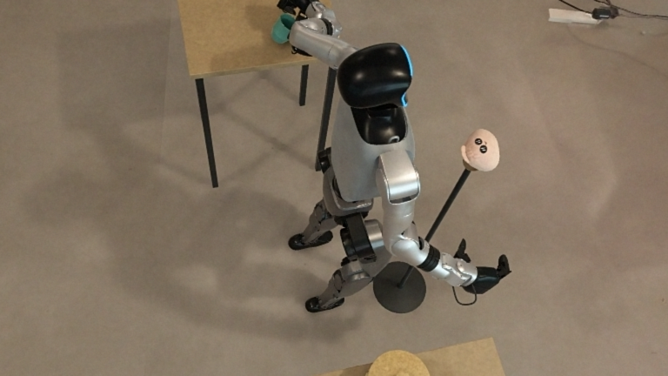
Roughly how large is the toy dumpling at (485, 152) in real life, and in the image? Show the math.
True span ≈ 8.5 cm
Edges: (467, 139), (498, 162)
Span in the image = √((498 − 467)² + (162 − 139)²) = 39 px
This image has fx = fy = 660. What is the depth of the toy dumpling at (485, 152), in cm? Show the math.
Depth = focal length × true span / span in the image = 660 × 8.5 / 39 = 143.8 cm
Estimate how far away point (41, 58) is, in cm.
260.5
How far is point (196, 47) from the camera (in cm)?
181.6
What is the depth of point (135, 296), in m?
2.216
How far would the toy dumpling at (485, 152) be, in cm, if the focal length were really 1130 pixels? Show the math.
Depth = focal length × true span / span in the image = 1130 × 8.5 / 39 = 246.3 cm
